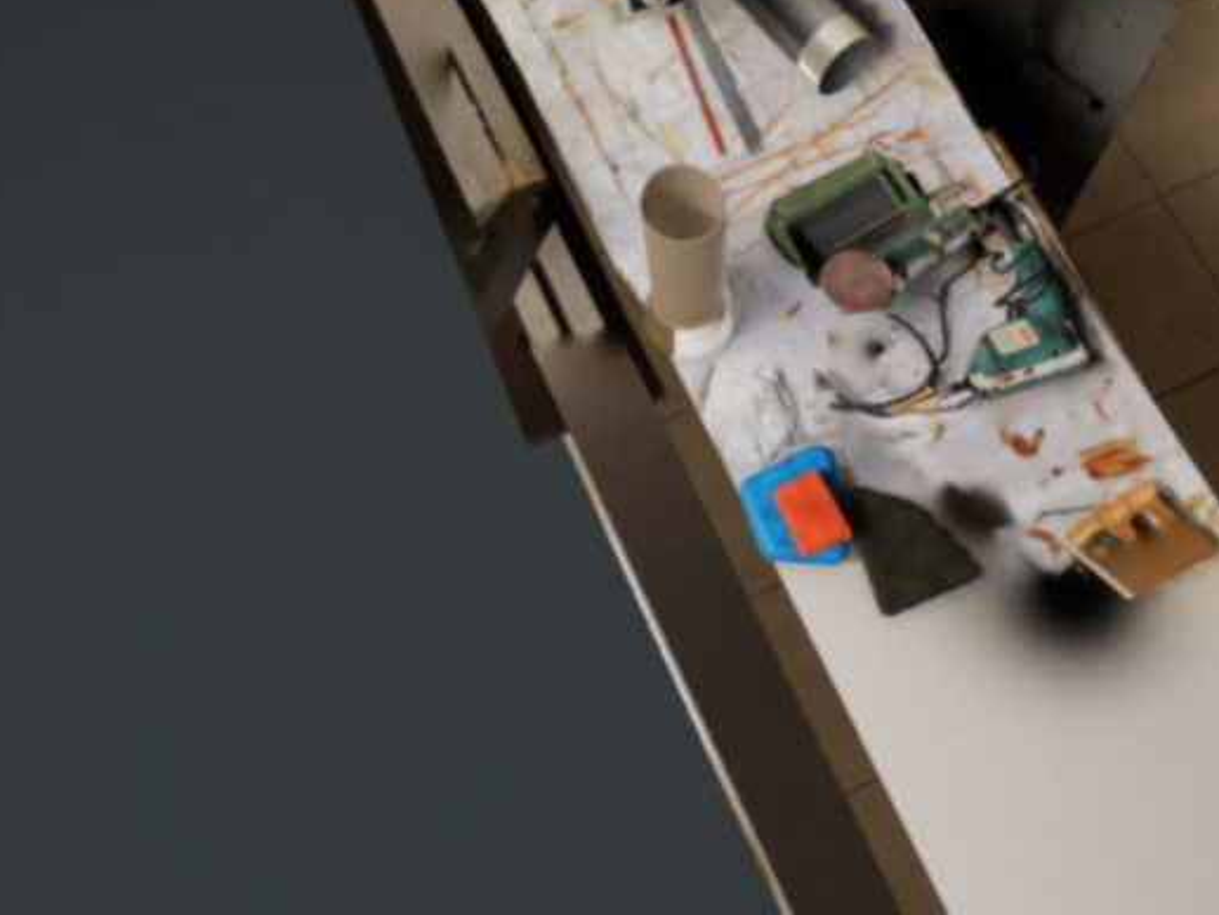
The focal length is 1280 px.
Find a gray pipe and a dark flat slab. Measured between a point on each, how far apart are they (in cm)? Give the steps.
Gray pipe: pixel (795, 15), depth ≈ 181.2 cm
Dark flat slab: pixel (923, 555), depth ≈ 165.2 cm
Gap across the image ≈ 76.8 cm
Depth gap = 181.2 − 165.2 = 16.0 cm
Distance = √(gap across the image² + depth gap²) = √(76.8² + 16.0²) = 78.4 cm
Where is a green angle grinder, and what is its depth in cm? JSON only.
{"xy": [845, 277], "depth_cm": 167.9}
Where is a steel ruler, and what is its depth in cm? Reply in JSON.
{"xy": [696, 17], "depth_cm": 193.0}
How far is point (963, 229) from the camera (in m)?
1.759
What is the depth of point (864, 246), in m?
1.805
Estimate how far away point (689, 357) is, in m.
1.751
